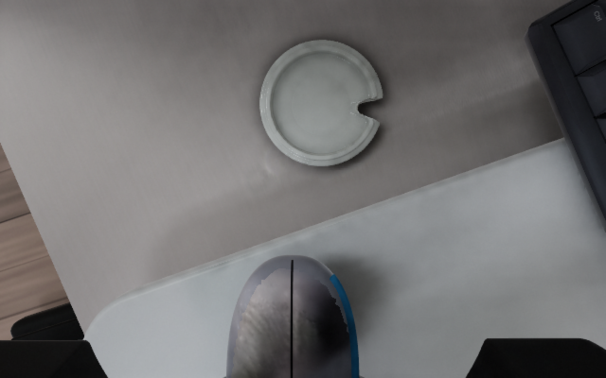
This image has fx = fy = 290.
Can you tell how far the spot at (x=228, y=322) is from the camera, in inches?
7 in
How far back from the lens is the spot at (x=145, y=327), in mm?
179 mm
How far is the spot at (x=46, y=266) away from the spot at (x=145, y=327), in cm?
117 cm
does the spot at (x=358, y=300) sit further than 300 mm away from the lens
no
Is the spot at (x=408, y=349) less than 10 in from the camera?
yes
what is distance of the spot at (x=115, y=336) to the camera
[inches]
7 in
